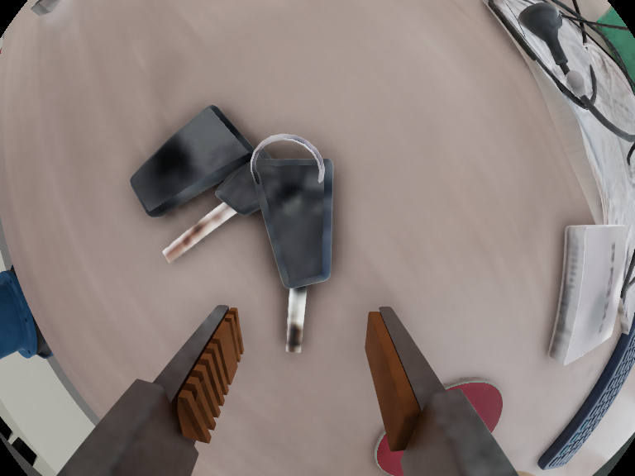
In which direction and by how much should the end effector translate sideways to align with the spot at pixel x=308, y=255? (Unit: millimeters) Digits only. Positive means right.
+1
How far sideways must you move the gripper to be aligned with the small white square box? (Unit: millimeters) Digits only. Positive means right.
+174
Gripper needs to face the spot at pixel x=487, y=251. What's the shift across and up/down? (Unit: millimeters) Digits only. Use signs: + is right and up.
[+90, +12]
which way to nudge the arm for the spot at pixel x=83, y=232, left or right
left
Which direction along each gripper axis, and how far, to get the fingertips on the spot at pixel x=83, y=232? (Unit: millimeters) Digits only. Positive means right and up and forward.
[-131, +22, +39]
